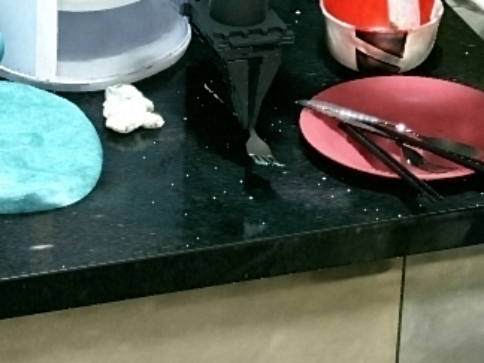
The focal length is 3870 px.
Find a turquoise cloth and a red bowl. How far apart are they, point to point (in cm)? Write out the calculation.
Turquoise cloth: pixel (0, 147), depth: about 379.7 cm
Red bowl: pixel (375, 47), depth: about 393.4 cm
Gap across the image: about 38.7 cm
Depth gap = 393.4 - 379.7 = 13.7 cm
Distance = sqrt(gap across the image^2 + depth gap^2) = sqrt(38.7^2 + 13.7^2) = 41.1 cm
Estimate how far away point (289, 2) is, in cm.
414.6
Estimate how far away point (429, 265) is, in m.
3.789
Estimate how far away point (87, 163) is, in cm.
378.3
